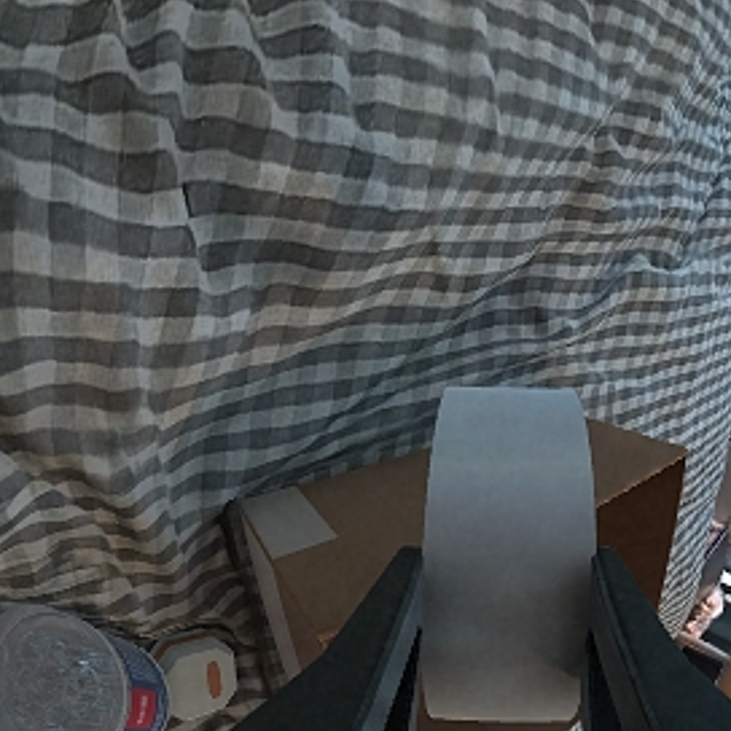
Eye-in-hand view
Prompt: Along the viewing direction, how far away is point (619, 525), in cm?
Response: 31.9 cm

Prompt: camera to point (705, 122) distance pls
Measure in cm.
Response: 35.5 cm

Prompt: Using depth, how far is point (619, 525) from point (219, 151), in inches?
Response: 12.5 in

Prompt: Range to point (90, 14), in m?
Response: 0.116 m

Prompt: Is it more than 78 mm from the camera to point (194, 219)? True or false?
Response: true

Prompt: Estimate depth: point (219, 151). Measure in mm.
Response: 150 mm

